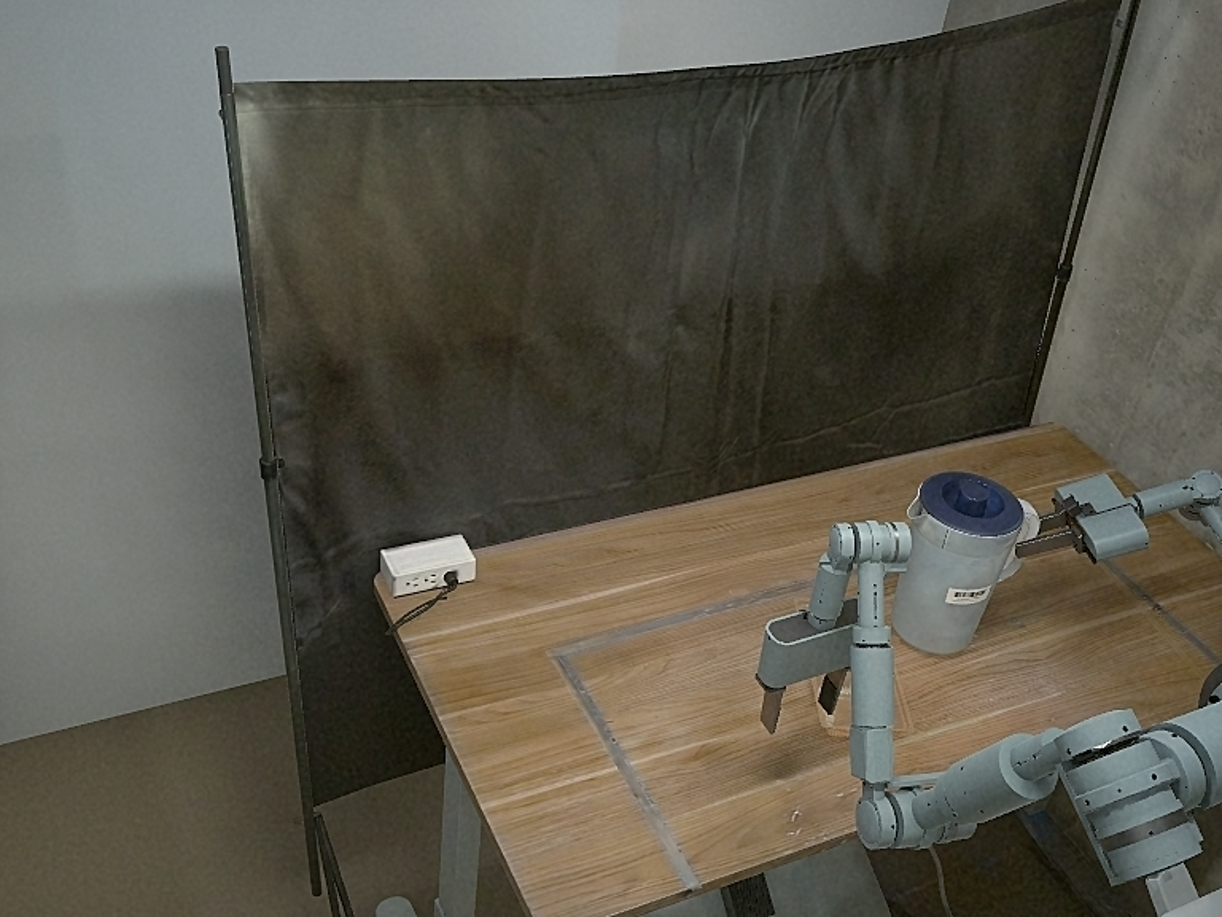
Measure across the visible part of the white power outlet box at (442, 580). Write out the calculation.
True size ≈ 14.1 cm
Endpoints: (391, 591), (475, 574)
Size in pixels = √((475 - 391)² + (591 - 574)²) = 86 px
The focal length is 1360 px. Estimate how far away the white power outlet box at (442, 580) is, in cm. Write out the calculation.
Depth = focal length · true size / size in pixels = 1360 · 14.1 / 86 = 223.0 cm
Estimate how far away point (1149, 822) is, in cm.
131.9
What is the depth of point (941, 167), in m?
2.293
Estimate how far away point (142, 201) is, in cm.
239.7
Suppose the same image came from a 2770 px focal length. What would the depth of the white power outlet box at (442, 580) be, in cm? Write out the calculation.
Depth = focal length · true size / size in pixels = 2770 · 14.1 / 86 = 454.2 cm
